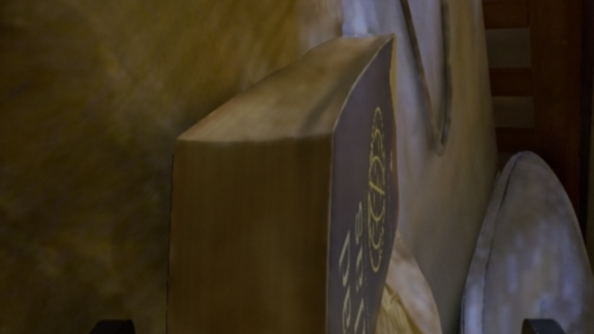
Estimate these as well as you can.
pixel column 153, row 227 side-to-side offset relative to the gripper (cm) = left 4
